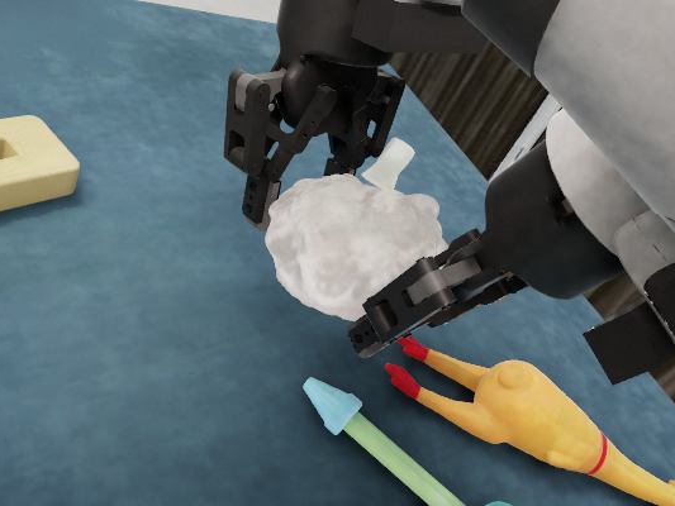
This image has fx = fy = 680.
At what distance from the camera does the yellow block at (19, 176) appear?

About 522 mm.

Is the loofah at (340, 254) or the yellow rubber chicken at (513, 395) the nearer one?

The loofah.

The surface at (526, 42) is how far from the camera?

About 178 mm.

Please tell me the depth of the surface at (543, 472) as seen from the camera.

About 568 mm.

So how far is the yellow rubber chicken at (513, 395) from the loofah at (340, 254)?

About 228 mm.

For this image, determine the depth of the surface at (516, 394).

About 533 mm.

